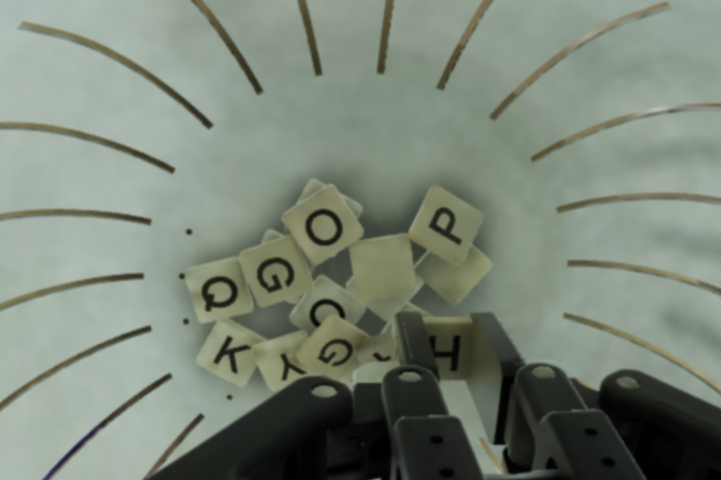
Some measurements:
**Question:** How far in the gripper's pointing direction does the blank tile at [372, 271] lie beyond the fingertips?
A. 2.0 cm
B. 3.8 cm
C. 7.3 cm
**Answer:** A. 2.0 cm

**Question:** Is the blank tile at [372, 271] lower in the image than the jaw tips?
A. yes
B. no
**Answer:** B. no

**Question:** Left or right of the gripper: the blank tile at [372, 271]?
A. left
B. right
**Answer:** A. left

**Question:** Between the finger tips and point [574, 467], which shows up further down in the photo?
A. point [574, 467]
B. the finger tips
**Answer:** A. point [574, 467]

